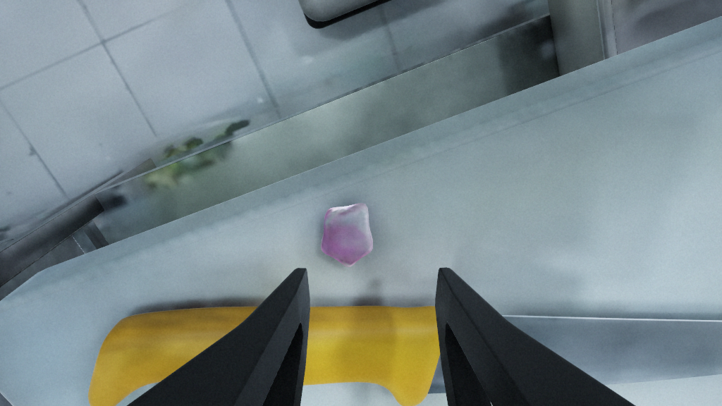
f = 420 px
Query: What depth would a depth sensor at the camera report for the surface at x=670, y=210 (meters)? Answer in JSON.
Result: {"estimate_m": 0.156}
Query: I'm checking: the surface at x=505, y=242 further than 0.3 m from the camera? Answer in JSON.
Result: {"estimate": false}
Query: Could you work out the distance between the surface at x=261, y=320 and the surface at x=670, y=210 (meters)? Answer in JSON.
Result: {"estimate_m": 0.154}
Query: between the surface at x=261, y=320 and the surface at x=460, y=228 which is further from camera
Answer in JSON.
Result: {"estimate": "surface at x=460, y=228"}
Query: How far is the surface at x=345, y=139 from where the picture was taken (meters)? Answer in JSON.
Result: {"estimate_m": 0.790}
